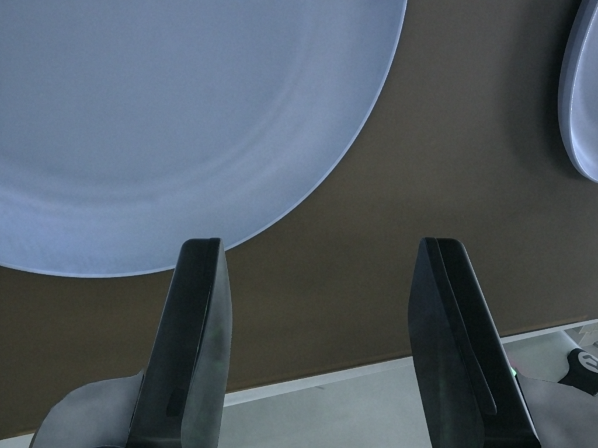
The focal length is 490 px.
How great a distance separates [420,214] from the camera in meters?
0.327

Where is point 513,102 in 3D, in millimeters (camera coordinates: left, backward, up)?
(-136, -311, 77)

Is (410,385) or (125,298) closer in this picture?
(125,298)

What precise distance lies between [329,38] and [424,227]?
0.161 m

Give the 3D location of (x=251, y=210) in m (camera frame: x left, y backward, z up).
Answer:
(0.023, -0.237, 0.006)

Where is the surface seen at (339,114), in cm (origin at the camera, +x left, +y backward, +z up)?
(-1.9, -23.3, 5.2)

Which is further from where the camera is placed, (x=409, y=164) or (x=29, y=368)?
(x=409, y=164)

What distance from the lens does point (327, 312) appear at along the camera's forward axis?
13.29 inches

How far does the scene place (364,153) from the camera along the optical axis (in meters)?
0.278

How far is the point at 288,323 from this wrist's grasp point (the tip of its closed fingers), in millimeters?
243

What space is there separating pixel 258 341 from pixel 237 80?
17.7 centimetres

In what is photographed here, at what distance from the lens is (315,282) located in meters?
0.316

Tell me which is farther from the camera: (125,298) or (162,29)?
(125,298)

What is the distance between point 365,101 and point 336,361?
21.7 centimetres

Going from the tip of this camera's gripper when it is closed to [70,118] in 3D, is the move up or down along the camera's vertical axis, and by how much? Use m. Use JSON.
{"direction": "up", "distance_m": 0.051}

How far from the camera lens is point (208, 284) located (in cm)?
7.1

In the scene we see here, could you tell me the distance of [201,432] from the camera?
0.062 meters

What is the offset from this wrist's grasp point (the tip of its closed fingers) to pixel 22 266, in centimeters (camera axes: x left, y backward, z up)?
(11.2, -10.2, -0.7)

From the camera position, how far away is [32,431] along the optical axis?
0.910 ft

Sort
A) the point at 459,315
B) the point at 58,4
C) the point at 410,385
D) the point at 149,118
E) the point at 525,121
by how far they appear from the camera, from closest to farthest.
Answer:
the point at 459,315, the point at 58,4, the point at 149,118, the point at 525,121, the point at 410,385

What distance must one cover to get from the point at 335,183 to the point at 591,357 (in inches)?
21.49

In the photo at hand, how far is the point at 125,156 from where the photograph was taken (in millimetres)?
209

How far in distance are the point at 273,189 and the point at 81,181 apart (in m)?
0.085

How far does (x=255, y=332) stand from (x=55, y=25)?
8.21 inches

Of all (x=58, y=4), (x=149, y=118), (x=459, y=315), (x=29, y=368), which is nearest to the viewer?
(x=459, y=315)

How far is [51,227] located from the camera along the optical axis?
20.4 centimetres

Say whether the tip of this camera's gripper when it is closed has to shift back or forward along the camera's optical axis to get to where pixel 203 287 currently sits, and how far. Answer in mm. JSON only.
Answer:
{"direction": "back", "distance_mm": 19}
